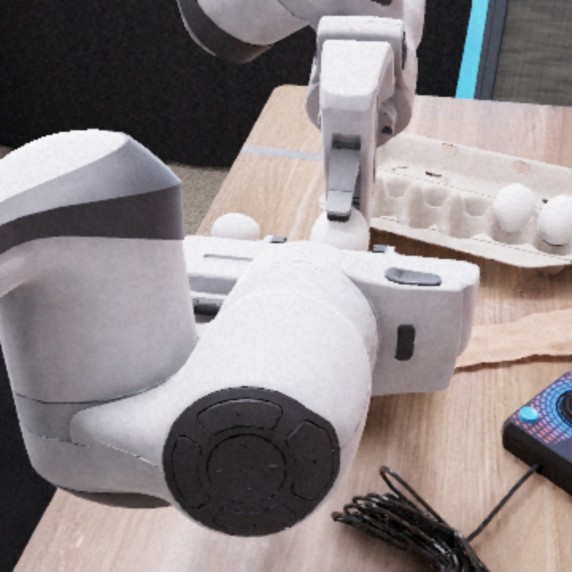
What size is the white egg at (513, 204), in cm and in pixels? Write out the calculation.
Physical size ≈ 4.6 cm
Endpoints: (505, 187), (524, 225)
Size in the image = √((524 - 505)² + (225 - 187)²) = 42 px
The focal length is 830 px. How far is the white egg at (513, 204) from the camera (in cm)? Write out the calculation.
Depth = focal length × physical size / size in the image = 830 × 4.6 / 42 = 90.9 cm
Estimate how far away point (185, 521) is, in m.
0.657
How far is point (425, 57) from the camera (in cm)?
235.5
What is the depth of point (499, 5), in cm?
224.1
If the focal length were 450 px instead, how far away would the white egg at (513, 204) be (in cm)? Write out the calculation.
Depth = focal length × physical size / size in the image = 450 × 4.6 / 42 = 49.3 cm
